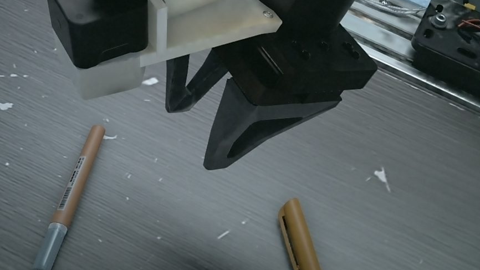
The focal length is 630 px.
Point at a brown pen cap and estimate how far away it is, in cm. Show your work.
Location: (303, 239)
Opposite edges: (286, 246), (311, 238)
Apparent size = √((311 − 286)² + (246 − 238)²) = 26 px
Physical size ≈ 1.7 cm
Distance from the camera = focal length × physical size ÷ apparent size = 630 × 1.7 ÷ 26 = 41.2 cm
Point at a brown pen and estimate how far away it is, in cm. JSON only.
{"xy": [71, 194], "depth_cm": 40.9}
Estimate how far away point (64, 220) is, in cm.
39.8
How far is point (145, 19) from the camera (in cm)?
24.5
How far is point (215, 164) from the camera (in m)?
0.344
